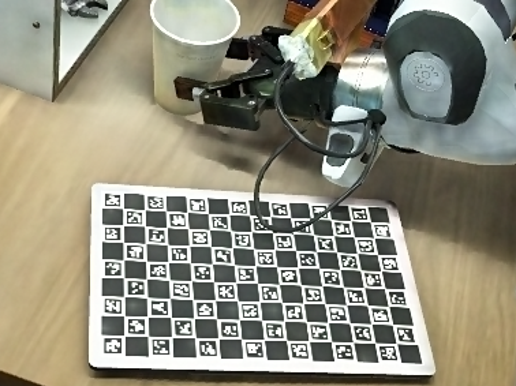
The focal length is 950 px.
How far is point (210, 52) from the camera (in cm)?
92.4
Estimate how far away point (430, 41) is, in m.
0.746
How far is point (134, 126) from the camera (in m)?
0.978
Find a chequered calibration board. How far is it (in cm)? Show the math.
Position in the image: (224, 308)
Edges: (90, 276), (416, 290)
Span in pixels = sqrt((416 - 90)^2 + (290 - 276)^2) = 326 px
Actual span: about 29.8 cm
Depth = focal length * actual span / span in pixels = 950 * 29.8 / 326 = 86.8 cm
